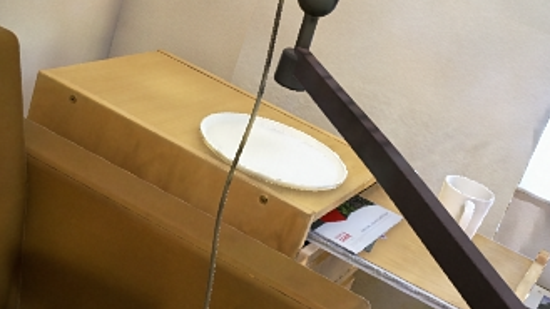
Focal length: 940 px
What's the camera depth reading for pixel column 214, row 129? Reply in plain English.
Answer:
Looking through the camera, pixel column 214, row 129 is about 5.3 feet away.
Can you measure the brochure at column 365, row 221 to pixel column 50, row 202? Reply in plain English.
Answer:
The distance from the brochure at column 365, row 221 to pixel column 50, row 202 is 1.7 feet.
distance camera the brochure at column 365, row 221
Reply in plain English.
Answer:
The brochure at column 365, row 221 has a depth from the camera of 5.2 feet.
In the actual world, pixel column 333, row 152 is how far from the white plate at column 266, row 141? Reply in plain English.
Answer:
The vector from pixel column 333, row 152 to the white plate at column 266, row 141 has a length of 0.4 feet.
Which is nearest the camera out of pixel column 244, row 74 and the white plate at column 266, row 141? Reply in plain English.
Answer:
Looking at pixel column 244, row 74 and the white plate at column 266, row 141, what sits nearer the lens is the white plate at column 266, row 141.
